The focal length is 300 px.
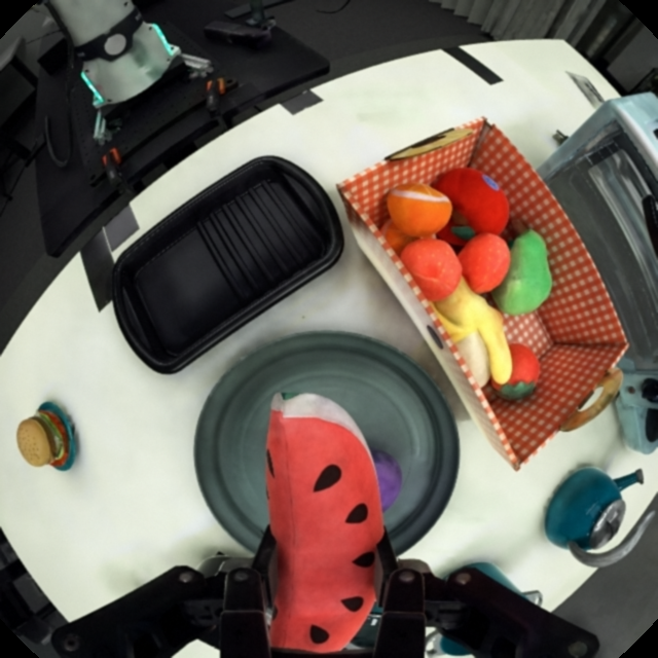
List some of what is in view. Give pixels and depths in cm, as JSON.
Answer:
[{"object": "watermelon toy", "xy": [330, 508], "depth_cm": 9.6}, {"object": "plush pear", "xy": [521, 278], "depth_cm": 23.3}, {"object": "black baking tray", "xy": [208, 289], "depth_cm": 29.8}, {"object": "plush orange", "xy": [425, 205], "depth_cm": 20.8}, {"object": "toy hamburger", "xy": [48, 431], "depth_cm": 24.6}, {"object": "teal kettle", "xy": [583, 495], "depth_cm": 23.3}]

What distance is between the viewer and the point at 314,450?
9.7cm

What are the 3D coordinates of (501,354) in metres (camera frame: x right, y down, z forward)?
(0.147, 0.022, 0.229)

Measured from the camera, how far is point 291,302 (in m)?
0.299

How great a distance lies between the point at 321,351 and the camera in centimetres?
28.6

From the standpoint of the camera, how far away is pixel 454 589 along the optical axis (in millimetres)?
63

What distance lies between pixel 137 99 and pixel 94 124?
12.6cm

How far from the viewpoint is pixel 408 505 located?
27.2 centimetres

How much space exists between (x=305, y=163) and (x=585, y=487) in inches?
20.49

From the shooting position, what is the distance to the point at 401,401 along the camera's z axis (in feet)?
0.928

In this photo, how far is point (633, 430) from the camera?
0.250m

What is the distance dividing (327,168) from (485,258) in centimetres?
20.3

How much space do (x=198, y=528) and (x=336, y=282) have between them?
1.059 feet

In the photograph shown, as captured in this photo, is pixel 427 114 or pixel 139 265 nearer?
pixel 139 265

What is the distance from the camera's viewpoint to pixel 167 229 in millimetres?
283

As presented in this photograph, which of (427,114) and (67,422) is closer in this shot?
(67,422)

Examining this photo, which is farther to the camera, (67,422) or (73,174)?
(73,174)

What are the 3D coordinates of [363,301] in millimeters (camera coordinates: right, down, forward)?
(34, -27, 299)
